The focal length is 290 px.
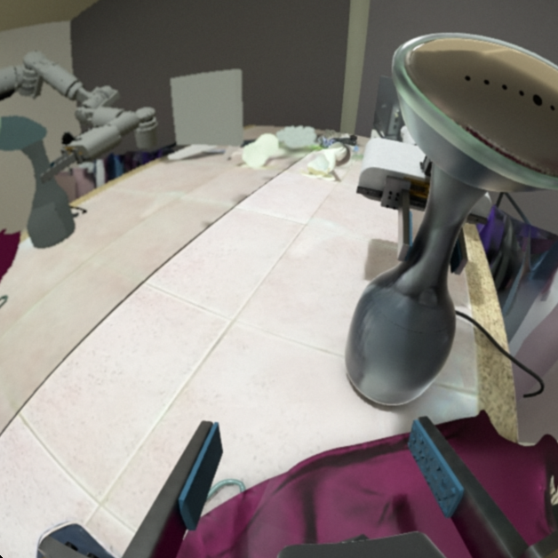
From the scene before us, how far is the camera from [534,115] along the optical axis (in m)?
0.068

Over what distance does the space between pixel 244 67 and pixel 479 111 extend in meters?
0.515

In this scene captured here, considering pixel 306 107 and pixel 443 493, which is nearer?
pixel 443 493

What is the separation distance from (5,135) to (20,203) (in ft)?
0.225

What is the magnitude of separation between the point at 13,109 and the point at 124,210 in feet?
0.641

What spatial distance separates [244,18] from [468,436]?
69.6cm

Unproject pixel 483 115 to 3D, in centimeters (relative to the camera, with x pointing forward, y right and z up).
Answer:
(7.7, 7.8, 6.2)

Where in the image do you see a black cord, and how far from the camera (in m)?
(466,317), 0.335 m

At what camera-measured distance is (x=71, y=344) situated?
11.43 inches

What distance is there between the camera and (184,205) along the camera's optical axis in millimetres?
437

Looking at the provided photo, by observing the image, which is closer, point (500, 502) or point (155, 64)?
point (500, 502)

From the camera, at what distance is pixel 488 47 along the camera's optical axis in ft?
0.217

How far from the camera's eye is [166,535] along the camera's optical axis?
61 millimetres

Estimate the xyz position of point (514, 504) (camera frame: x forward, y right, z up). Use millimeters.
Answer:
(124, 186, -191)

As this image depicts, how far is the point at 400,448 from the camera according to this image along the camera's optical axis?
0.673 ft

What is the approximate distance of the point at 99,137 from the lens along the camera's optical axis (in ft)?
0.825

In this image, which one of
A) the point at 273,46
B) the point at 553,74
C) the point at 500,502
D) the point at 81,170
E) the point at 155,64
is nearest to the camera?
the point at 553,74

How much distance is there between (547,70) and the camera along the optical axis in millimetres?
58
